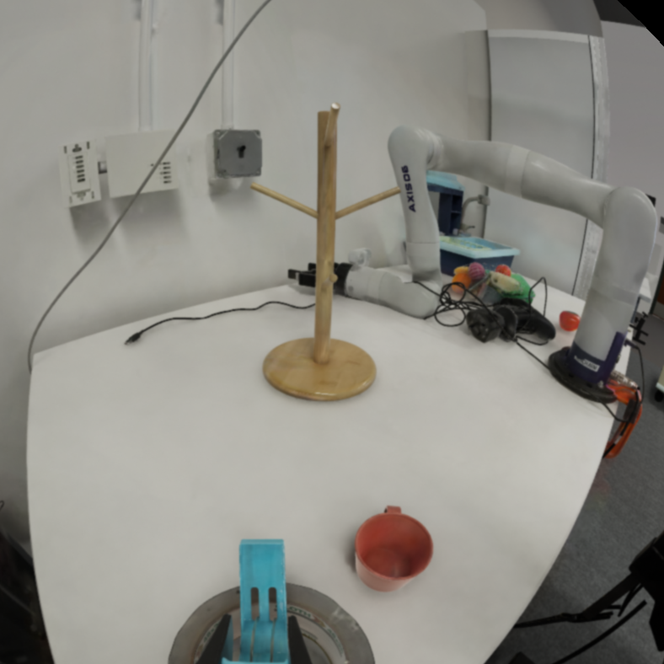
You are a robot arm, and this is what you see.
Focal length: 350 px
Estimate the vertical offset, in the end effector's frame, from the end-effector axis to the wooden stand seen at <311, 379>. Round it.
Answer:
3 inches up
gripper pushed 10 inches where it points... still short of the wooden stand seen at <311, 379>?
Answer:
yes
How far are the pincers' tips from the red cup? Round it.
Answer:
approximately 7 inches
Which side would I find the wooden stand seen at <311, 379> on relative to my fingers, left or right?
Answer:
right
